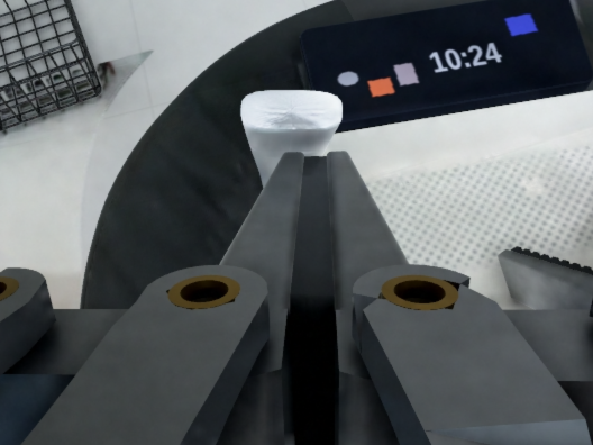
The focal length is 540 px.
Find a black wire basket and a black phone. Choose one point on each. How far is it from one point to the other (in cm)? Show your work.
Black wire basket: at (56, 102), depth: about 83.5 cm
Black phone: at (510, 53), depth: about 28.5 cm
Gap in the image plane: about 48.7 cm
Depth gap = 83.5 - 28.5 = 55.0 cm
Straight-line distance = sqrt(gap in the image plane^2 + depth gap^2) = sqrt(48.7^2 + 55.0^2) = 73.5 cm
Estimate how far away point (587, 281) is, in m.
0.17
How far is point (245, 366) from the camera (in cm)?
3.9
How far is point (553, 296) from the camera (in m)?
0.18
